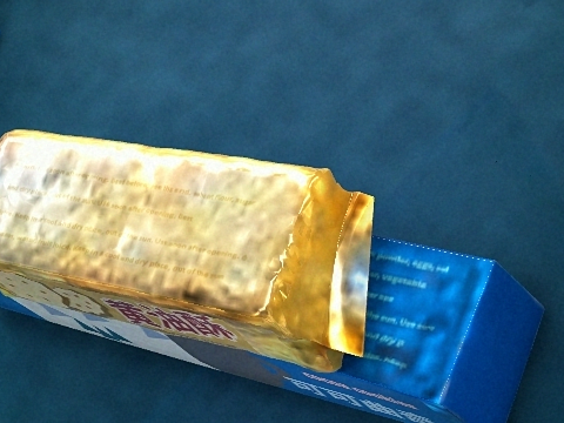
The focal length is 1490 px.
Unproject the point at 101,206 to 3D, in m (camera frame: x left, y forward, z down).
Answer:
(0.063, 0.520, -0.002)

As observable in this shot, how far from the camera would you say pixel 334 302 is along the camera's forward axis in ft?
1.592

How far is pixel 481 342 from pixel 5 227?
0.177 meters

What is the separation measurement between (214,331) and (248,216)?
0.146ft

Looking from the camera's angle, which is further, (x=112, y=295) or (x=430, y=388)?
(x=112, y=295)

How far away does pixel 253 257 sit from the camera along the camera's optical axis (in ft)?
1.579

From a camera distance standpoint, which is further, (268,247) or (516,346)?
(516,346)

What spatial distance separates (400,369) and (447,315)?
0.077 ft

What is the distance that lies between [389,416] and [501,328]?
0.061 meters

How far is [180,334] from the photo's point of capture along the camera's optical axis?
52.6 centimetres

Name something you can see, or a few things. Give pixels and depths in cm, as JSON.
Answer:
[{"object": "gold cookie pack", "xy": [250, 223], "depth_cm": 48.7}]

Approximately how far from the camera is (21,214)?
1.762 ft

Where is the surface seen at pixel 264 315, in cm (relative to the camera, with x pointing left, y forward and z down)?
(0.5, 47.2, 3.3)

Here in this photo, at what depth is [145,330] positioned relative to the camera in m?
0.568

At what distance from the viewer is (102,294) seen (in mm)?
515

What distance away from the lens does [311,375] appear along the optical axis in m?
0.521

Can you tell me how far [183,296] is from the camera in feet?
1.605

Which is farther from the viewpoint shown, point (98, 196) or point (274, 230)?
point (98, 196)
